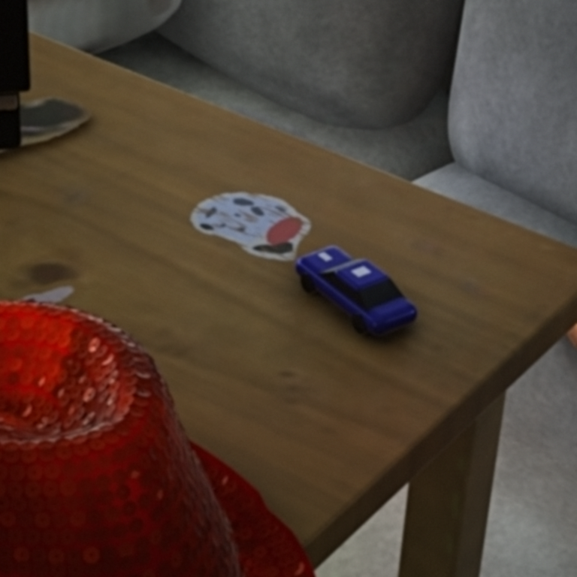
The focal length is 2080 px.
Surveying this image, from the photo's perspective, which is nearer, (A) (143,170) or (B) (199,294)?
(B) (199,294)

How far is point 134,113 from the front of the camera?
1.107 metres

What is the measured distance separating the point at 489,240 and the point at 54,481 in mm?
385

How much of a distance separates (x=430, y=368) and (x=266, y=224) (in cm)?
13.6

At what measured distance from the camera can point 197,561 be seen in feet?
2.378

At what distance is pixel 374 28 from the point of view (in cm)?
201.0

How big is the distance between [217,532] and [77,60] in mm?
471

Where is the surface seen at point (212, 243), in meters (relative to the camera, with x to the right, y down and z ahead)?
(-0.037, -0.022, 1.007)

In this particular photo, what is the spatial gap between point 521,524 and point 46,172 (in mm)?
609

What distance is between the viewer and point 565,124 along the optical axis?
1880 millimetres

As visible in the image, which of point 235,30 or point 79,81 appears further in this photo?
point 235,30

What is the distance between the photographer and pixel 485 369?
933 millimetres

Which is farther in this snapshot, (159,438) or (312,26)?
(312,26)

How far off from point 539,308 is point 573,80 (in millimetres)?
921

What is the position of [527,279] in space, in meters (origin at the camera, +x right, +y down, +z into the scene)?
(0.114, -0.004, 0.996)

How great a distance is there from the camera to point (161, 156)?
3.516 feet

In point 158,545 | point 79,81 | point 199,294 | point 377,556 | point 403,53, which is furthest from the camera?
point 403,53

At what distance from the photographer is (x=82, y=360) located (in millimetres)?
757

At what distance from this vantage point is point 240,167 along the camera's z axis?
106.7 cm

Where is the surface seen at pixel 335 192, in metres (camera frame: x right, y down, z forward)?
(0.024, -0.048, 1.052)

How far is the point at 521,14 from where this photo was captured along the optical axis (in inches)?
74.95

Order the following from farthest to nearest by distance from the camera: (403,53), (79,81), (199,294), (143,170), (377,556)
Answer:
(403,53) → (377,556) → (79,81) → (143,170) → (199,294)

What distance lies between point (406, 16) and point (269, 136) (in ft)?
3.071
